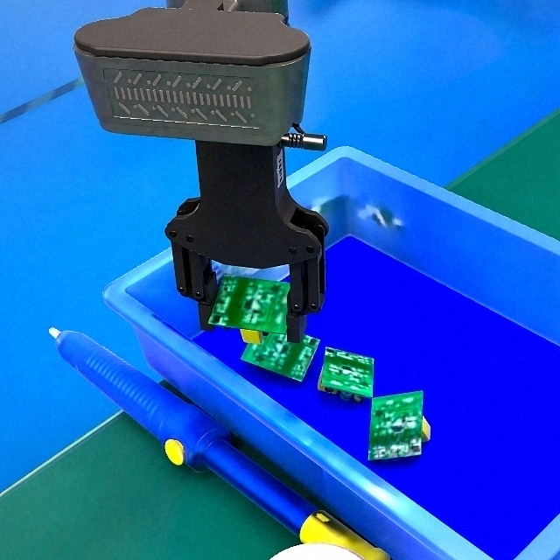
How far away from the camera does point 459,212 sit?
0.716 m

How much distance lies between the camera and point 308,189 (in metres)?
0.775

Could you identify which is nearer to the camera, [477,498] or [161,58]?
[161,58]

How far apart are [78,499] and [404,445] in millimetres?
218

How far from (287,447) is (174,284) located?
0.171 meters

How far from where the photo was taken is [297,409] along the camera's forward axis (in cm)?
67.7

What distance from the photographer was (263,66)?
1.218 feet

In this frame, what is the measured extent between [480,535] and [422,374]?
0.458 feet

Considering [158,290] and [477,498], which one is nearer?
[477,498]

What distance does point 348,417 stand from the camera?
0.665 metres

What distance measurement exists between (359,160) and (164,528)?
33.3 cm

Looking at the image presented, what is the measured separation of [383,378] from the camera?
0.691 m

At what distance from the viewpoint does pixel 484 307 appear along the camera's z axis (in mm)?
738

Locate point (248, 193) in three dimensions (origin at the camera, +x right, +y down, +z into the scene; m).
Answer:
(-0.017, -0.046, 0.519)

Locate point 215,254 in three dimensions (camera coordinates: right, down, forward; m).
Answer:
(-0.036, -0.015, 0.548)

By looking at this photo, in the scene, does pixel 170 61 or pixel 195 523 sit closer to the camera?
pixel 170 61

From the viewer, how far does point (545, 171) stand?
87.7 cm
